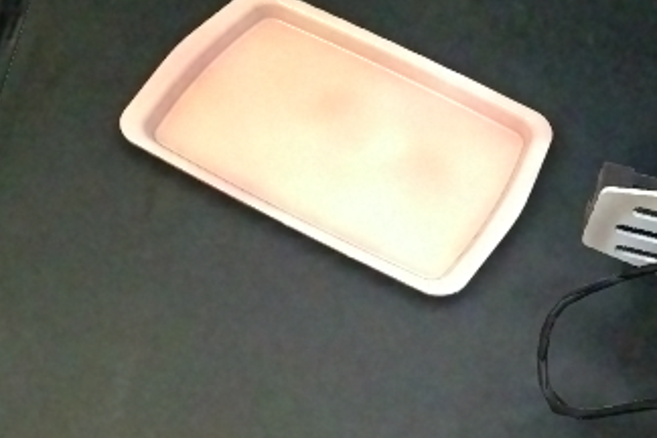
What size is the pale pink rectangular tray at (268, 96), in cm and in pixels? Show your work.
True span ≈ 22.6 cm
Edge pixels: (174, 50), (514, 220)
Apparent span = √((514 − 174)² + (220 − 50)²) = 380 px
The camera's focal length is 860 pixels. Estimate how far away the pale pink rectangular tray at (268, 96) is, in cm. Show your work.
Depth = focal length × true span / apparent span = 860 × 22.6 / 380 = 51.1 cm
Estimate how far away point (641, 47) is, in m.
0.58
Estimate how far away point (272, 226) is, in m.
0.47
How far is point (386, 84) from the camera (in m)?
0.53
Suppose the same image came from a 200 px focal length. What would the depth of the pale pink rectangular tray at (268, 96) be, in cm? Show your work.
Depth = focal length × true span / apparent span = 200 × 22.6 / 380 = 11.9 cm
